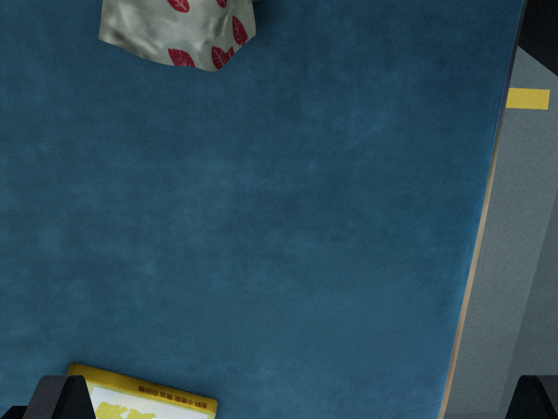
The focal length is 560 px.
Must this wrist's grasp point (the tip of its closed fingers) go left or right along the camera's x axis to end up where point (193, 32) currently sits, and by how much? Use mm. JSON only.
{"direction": "left", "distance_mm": 50}

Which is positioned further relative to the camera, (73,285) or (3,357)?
(3,357)

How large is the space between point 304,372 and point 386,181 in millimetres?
218

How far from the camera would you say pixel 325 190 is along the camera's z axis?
1.404 ft

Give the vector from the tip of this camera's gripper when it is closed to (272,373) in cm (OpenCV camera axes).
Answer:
(-1.1, 12.2, 42.0)

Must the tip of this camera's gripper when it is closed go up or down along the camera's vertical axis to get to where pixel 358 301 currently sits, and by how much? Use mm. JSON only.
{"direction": "down", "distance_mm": 45}

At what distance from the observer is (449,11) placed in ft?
1.174

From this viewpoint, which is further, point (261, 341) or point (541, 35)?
point (541, 35)

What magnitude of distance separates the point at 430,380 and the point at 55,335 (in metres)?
0.357

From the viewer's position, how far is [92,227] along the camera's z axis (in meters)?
0.442

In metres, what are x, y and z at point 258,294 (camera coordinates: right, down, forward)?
(-0.018, 0.073, 0.483)

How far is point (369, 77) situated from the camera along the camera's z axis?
381 mm

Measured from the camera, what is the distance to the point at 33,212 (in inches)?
17.06

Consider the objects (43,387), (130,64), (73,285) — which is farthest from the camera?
(73,285)

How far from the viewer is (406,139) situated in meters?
0.406

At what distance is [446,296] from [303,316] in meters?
0.126

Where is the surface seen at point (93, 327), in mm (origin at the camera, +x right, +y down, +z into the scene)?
(-166, 106, 500)

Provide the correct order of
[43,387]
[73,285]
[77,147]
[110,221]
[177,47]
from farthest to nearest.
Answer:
[73,285], [110,221], [77,147], [177,47], [43,387]

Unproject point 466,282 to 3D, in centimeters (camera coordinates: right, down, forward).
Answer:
(16.1, 6.3, 48.2)

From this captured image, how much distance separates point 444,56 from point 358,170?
10.0cm

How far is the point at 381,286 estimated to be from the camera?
48.1 centimetres

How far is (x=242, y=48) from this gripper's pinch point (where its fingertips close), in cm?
28.9

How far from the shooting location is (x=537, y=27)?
570 millimetres

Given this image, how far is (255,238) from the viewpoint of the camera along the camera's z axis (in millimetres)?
451

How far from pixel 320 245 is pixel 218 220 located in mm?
86

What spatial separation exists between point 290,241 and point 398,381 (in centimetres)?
20.2

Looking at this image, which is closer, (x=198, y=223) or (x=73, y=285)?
(x=198, y=223)
